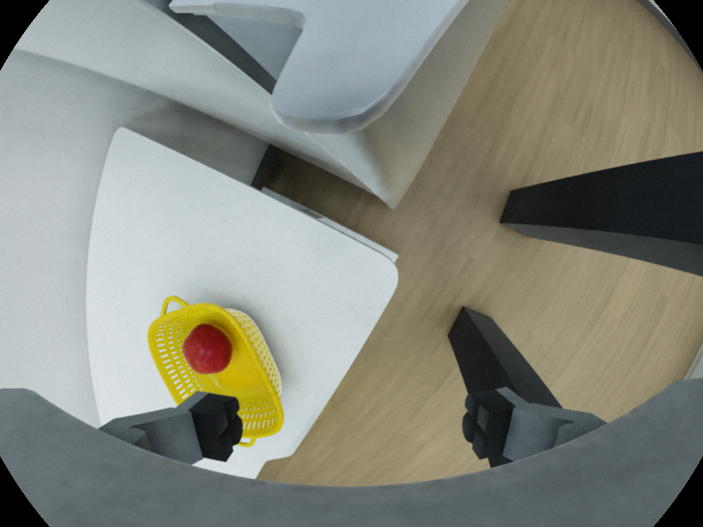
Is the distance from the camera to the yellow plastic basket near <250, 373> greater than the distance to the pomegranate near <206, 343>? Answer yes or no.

yes

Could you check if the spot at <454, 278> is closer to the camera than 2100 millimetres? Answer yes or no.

yes

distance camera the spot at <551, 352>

994 millimetres

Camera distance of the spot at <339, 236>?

321 millimetres

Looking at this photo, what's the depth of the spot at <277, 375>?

340 millimetres

